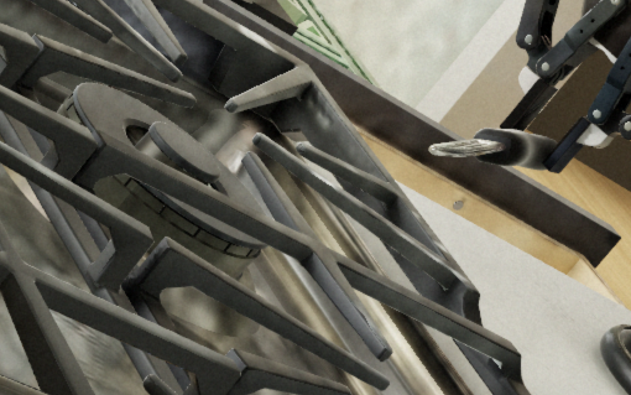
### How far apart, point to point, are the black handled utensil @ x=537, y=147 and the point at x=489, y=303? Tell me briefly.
I get 0.11 m.

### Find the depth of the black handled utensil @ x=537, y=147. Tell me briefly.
1.56 m.

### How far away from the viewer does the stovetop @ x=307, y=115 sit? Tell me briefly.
Around 1.42 m.

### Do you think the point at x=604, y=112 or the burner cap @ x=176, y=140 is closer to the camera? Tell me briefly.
Going with the burner cap @ x=176, y=140.

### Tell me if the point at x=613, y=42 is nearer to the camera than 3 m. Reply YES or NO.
YES

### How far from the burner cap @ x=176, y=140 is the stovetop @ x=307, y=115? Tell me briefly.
About 0.18 m apart.

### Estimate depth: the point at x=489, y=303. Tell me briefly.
1.49 m, roughly.

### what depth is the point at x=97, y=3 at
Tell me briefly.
I'd say 1.26 m.

